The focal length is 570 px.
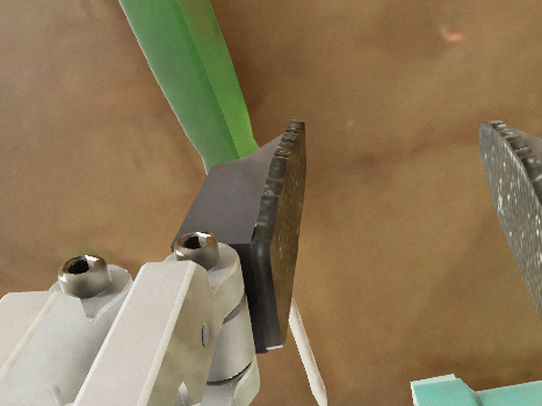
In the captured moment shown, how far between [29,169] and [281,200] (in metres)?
0.150

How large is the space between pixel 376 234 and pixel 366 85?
2.26 inches

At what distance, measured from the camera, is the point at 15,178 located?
0.704ft

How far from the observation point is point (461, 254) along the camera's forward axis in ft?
0.694

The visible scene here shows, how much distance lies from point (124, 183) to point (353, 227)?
0.278ft

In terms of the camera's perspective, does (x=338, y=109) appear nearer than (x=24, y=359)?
No

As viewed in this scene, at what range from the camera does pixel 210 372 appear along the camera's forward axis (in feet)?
0.249

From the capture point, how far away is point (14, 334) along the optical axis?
0.176 ft

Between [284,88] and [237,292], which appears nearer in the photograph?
[237,292]

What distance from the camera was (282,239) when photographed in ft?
0.295

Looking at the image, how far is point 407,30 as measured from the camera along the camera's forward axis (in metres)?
0.179

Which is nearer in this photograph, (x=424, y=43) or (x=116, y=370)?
(x=116, y=370)

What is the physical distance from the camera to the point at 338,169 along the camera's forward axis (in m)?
0.202

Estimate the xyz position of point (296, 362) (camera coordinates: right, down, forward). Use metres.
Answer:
(0.011, 0.068, 0.241)

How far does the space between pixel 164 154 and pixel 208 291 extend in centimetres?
14.6

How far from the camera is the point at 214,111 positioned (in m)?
0.174

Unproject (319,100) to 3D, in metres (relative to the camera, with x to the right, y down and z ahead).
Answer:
(0.017, -0.035, 0.192)
